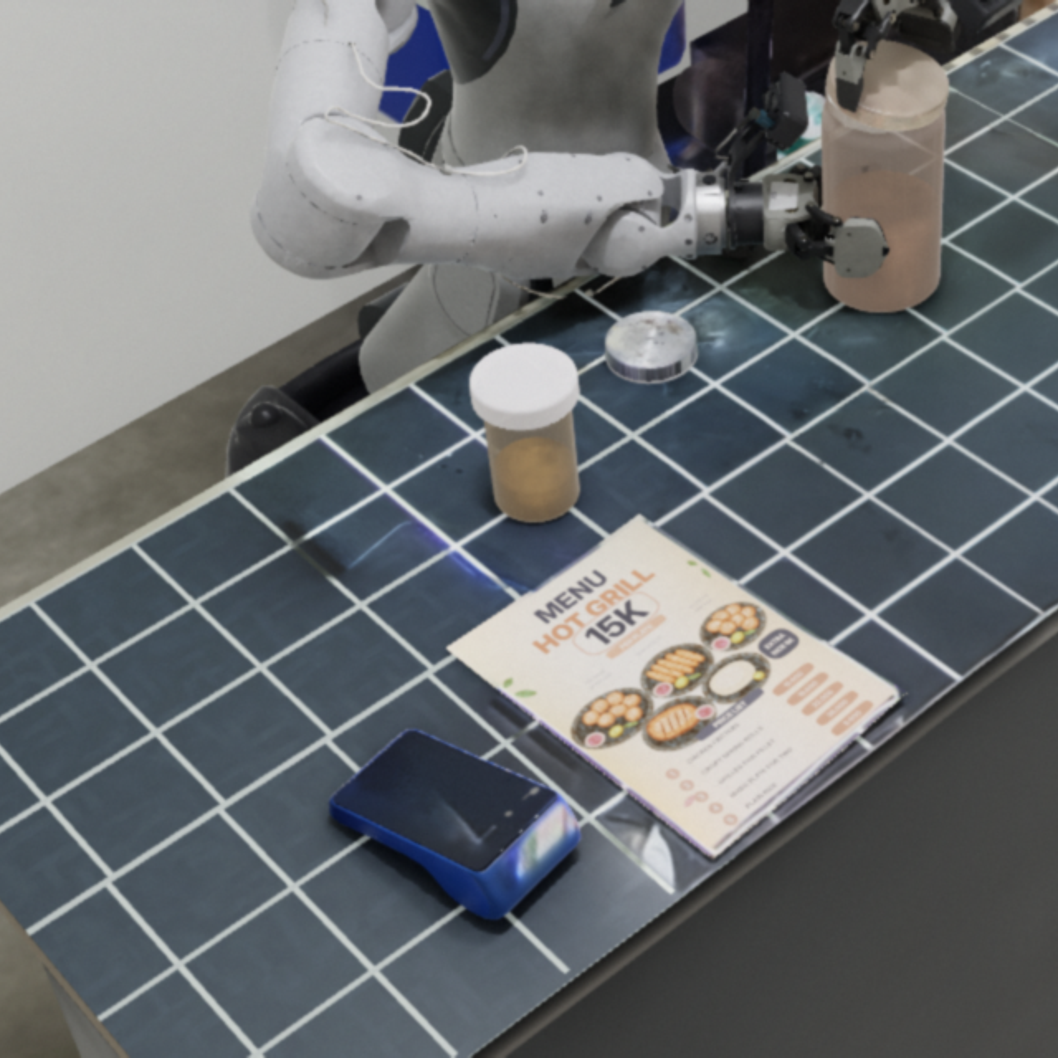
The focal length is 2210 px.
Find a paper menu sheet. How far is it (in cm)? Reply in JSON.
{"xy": [685, 708], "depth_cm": 170.7}
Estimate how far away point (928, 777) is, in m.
1.79
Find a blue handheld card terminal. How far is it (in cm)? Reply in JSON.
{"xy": [533, 829], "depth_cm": 156.6}
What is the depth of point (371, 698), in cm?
173.6
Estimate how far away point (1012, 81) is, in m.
2.30
